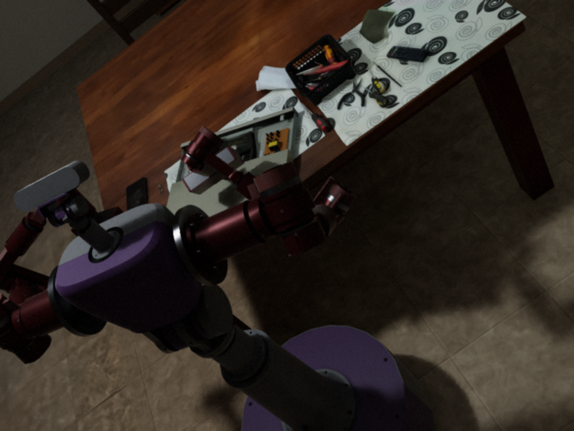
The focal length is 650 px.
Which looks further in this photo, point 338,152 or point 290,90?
point 290,90

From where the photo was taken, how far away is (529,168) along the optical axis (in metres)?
2.237

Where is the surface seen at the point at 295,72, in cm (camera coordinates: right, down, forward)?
(2.6, -46.0, 208.9)

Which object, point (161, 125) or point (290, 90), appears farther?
point (161, 125)

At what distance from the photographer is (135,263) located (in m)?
1.265

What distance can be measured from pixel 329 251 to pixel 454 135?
0.711 meters

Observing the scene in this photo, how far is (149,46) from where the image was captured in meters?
2.770

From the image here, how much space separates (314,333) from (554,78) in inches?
56.77

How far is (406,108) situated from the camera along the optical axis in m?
1.811

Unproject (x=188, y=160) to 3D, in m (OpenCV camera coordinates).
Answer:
(-0.246, -0.138, 1.624)

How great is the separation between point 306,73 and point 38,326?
1070 millimetres

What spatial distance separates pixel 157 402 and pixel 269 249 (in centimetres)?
80.2

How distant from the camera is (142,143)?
2384mm

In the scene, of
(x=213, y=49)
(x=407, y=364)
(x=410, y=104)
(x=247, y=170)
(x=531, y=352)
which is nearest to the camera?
(x=410, y=104)

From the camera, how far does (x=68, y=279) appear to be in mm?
1333

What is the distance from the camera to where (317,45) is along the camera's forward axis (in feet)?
6.761

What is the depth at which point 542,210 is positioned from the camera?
7.623 feet
